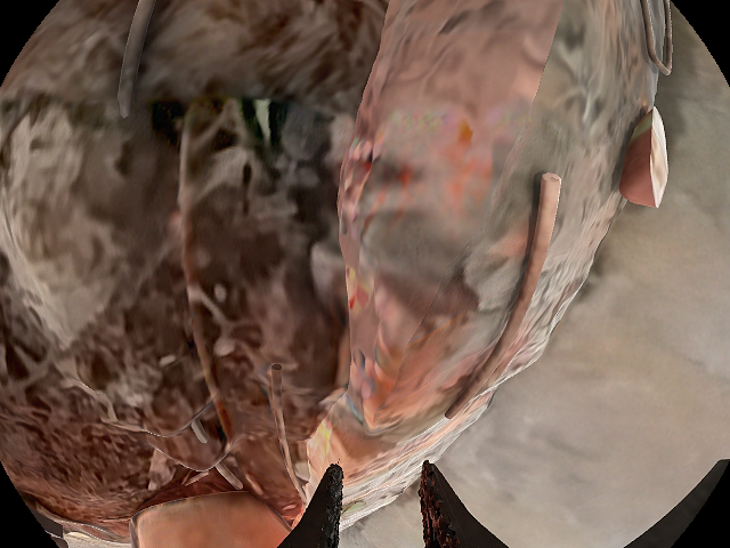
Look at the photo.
**What's the distance to the curved brown rod at (526, 297) from the camera position? Use a full sentence.**
The curved brown rod at (526, 297) is at a depth of 104 millimeters.

**Farther one, the thin brown rod at (277, 396) or the spot at pixel (497, 502)? Use a full sentence.**
Seen from the camera, of the thin brown rod at (277, 396) and the spot at pixel (497, 502) the further one is the spot at pixel (497, 502).

**Estimate the extra distance from the camera to the spot at pixel (548, 355) compared with the spot at pixel (599, 287). Use a full sentence.**
Subtracting the depth of the spot at pixel (599, 287) from that of the spot at pixel (548, 355) gives 36 millimeters.

**Estimate the distance between the camera and the spot at pixel (606, 456). Use a full sentence.**
In this image, the depth of the spot at pixel (606, 456) is roughly 135 millimeters.

